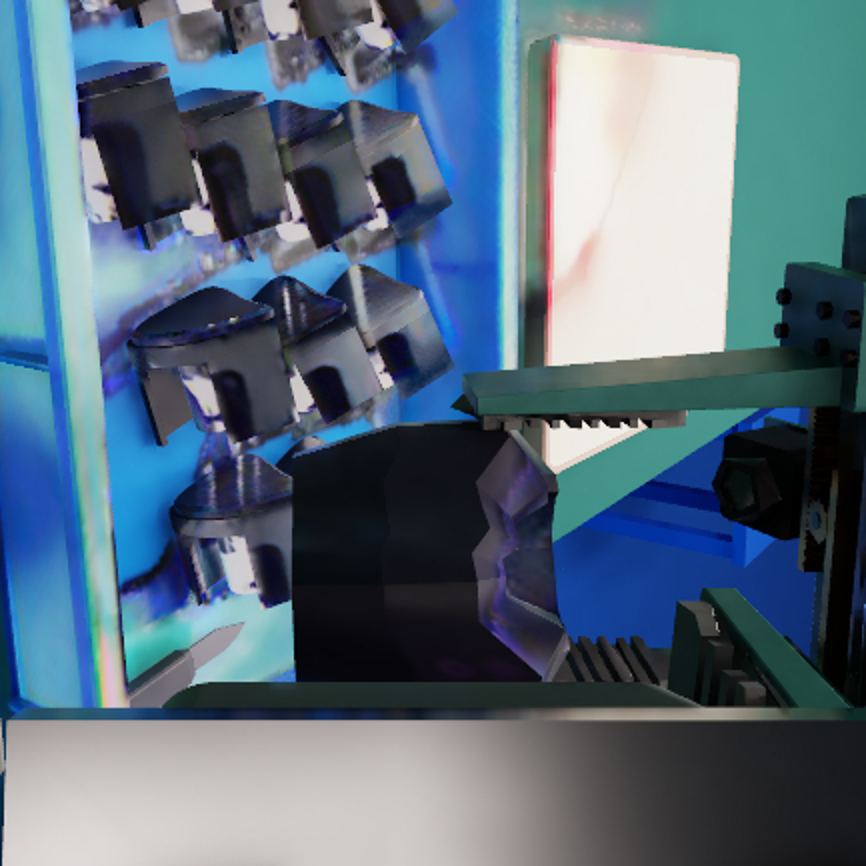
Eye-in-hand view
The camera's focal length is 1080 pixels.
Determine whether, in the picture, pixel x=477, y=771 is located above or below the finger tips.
Below.
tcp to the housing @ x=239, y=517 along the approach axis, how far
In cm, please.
33.0 cm.
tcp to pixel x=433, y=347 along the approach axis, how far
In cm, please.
42.5 cm.
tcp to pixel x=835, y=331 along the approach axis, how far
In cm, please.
10.6 cm.
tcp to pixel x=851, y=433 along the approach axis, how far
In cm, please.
12.5 cm.
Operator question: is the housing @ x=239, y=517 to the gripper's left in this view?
Yep.
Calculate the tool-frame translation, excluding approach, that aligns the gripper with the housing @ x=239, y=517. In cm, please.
Left: 2.9 cm and down: 12.6 cm.
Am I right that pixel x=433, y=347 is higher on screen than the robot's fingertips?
Yep.
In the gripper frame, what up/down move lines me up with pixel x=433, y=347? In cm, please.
Down: 7.3 cm.
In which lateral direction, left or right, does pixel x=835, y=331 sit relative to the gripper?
Right.
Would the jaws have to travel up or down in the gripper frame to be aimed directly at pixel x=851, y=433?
Down.
